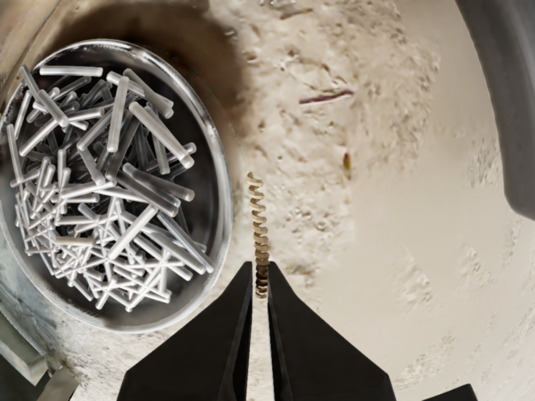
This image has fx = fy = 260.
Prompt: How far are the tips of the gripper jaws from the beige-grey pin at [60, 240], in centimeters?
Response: Looks like 18.3 cm.

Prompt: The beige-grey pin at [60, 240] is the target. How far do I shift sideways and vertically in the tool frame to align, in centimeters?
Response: Move 17.2 cm to the left and 3.0 cm down.

